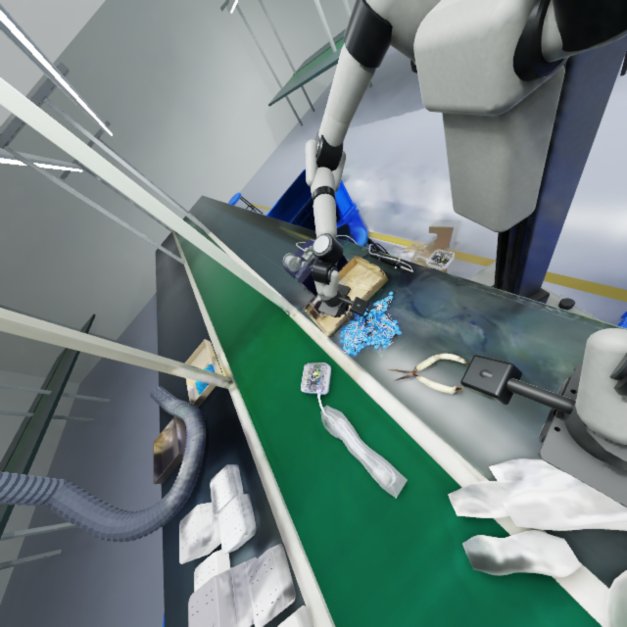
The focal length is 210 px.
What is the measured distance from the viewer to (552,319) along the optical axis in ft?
1.53

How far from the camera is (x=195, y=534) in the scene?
60.8cm

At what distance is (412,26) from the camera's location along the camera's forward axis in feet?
1.23

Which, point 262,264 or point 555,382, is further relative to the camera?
point 262,264

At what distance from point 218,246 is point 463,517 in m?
2.24

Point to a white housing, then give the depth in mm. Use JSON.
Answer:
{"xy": [190, 532], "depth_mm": 620}

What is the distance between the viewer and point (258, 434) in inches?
30.17

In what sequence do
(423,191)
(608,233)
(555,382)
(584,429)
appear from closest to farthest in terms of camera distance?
(584,429)
(555,382)
(608,233)
(423,191)

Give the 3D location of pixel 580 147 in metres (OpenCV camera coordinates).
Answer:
(0.563, -0.350, 0.449)

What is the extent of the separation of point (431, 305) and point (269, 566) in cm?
78.1

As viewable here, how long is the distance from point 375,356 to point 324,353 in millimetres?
192

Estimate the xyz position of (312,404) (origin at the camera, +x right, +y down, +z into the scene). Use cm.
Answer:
(-0.5, 29.9, 70.3)

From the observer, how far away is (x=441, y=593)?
1.260 feet

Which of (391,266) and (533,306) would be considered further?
(391,266)

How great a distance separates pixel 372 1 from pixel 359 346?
705 millimetres

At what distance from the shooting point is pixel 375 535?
0.47m

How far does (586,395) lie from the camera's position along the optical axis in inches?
6.05

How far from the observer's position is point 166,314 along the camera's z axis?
191.6cm
